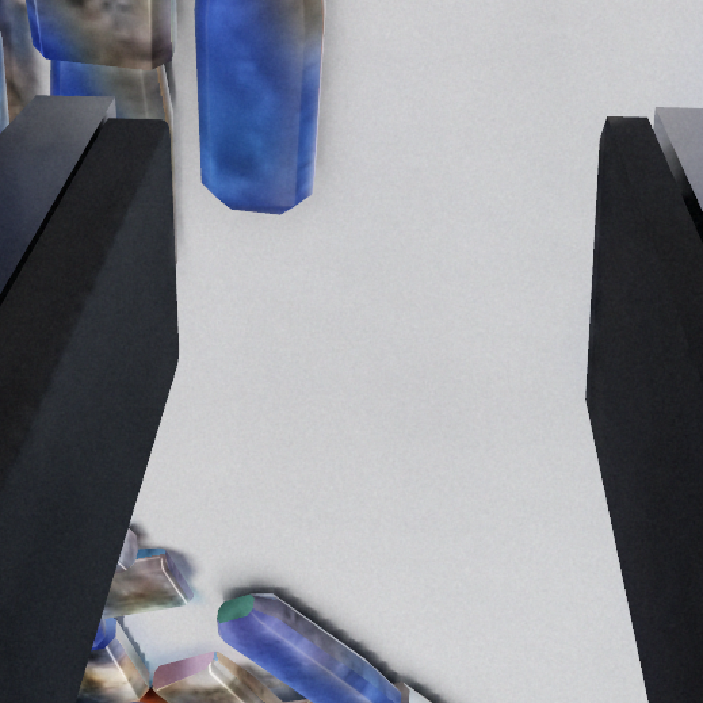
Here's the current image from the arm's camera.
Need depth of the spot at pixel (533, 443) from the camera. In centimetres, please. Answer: Close to 18.3 centimetres.
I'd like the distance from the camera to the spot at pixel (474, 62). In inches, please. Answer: Maybe 5.3 inches.
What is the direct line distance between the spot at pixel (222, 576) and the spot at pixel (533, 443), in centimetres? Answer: Around 5.7 centimetres.
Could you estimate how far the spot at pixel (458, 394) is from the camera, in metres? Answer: 0.176 metres or so.
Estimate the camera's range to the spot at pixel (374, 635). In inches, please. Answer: It's 8.9 inches away.
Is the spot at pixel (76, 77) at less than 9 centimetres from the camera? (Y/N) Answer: N
